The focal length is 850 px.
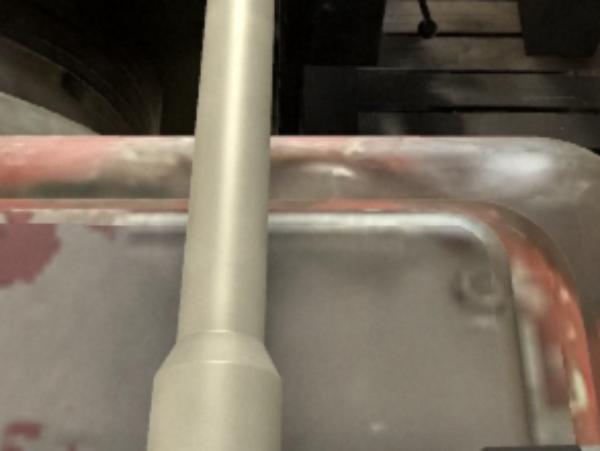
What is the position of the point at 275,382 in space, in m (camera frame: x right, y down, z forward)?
(-0.005, 0.029, 0.166)

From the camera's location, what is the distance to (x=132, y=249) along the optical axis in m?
0.196

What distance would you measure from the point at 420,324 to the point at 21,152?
0.422ft

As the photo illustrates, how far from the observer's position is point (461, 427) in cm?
18.1

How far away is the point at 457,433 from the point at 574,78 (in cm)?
167.8

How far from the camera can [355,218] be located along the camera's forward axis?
7.85 inches

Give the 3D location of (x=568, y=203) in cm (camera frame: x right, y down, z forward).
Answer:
(7.4, -0.6, 23.6)

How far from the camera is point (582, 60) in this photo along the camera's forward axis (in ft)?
5.749

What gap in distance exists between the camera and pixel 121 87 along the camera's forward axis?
42.9cm

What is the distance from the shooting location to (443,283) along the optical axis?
0.193 m

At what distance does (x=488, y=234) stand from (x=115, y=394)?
0.090m

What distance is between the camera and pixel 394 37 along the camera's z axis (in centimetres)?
177.3

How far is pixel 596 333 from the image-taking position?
22.2cm

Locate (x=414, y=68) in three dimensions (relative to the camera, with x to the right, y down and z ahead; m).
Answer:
(0.239, -0.327, 1.744)

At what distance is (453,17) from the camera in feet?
5.882
